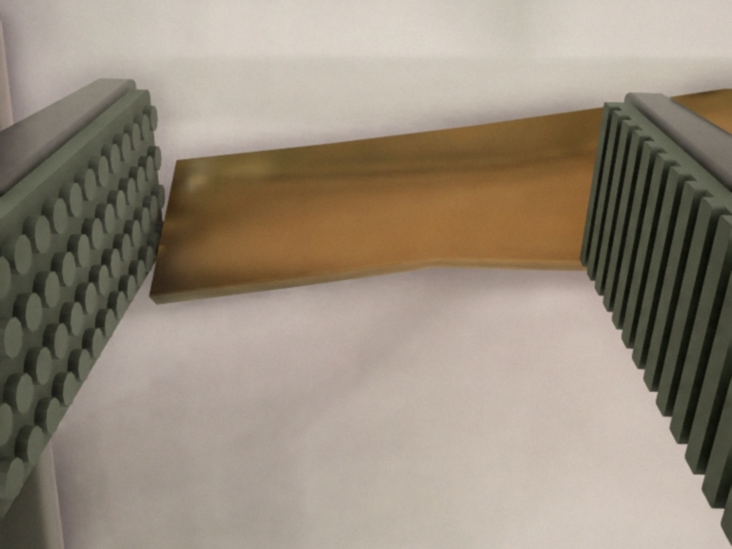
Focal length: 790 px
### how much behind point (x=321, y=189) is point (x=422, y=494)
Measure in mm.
About 35 mm

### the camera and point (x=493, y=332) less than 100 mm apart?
Nope

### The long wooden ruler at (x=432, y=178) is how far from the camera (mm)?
About 111 mm

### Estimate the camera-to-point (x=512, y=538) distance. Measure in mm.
About 148 mm

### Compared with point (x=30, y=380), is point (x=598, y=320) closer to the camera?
Nope

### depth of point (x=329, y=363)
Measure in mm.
About 136 mm

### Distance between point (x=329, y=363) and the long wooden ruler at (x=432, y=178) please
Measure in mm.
About 41 mm

